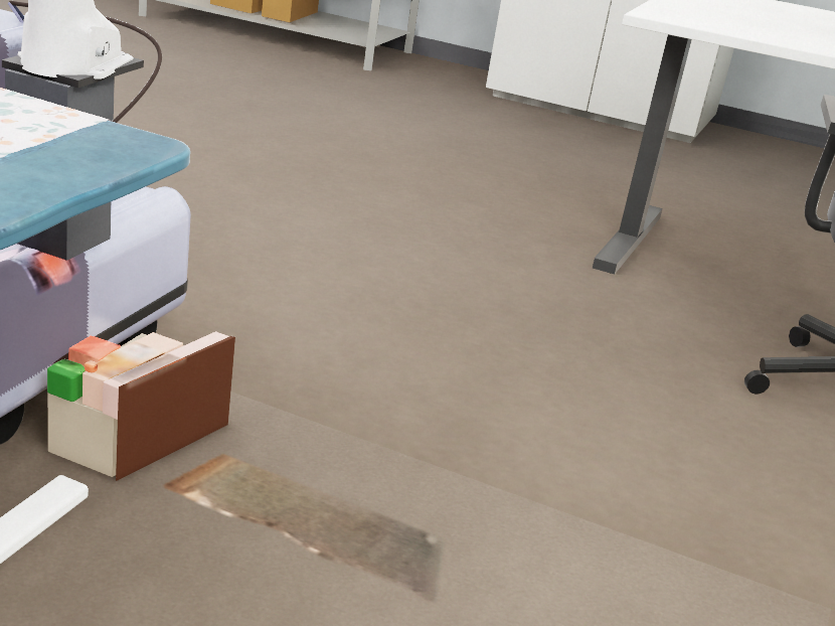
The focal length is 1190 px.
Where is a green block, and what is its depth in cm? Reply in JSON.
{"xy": [61, 384], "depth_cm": 230.5}
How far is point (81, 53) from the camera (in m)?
2.123
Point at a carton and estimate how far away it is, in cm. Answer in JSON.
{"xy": [123, 435], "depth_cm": 230.3}
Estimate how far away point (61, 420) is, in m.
2.351
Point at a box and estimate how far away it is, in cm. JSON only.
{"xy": [120, 359], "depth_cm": 233.7}
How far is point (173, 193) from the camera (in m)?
2.651
